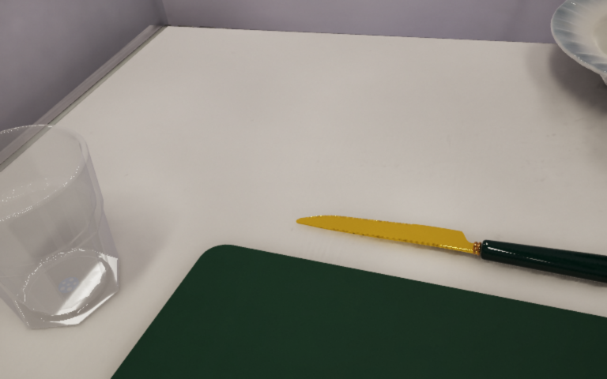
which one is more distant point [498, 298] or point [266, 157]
point [266, 157]
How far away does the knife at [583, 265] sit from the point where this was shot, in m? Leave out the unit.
0.293
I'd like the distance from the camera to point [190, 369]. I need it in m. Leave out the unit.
0.268
